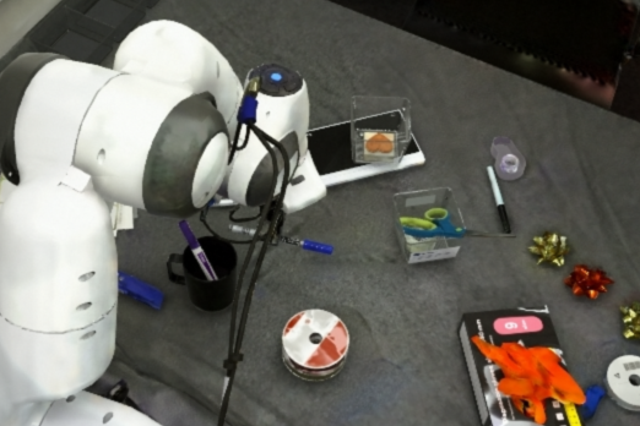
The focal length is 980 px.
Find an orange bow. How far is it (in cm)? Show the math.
Location: (596, 284)
Edge pixels: (574, 266), (600, 292)
Apparent size = √((600 - 574)² + (292 - 266)²) = 37 px
Real size ≈ 5.7 cm
Distance from the camera = focal length · real size / apparent size = 980 · 5.7 / 37 = 151.0 cm
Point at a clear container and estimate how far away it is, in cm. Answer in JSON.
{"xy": [423, 201], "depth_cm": 159.5}
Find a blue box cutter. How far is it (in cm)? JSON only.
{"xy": [145, 296], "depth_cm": 153.7}
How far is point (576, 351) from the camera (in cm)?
149.6
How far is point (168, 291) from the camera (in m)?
1.556
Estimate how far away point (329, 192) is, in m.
1.674
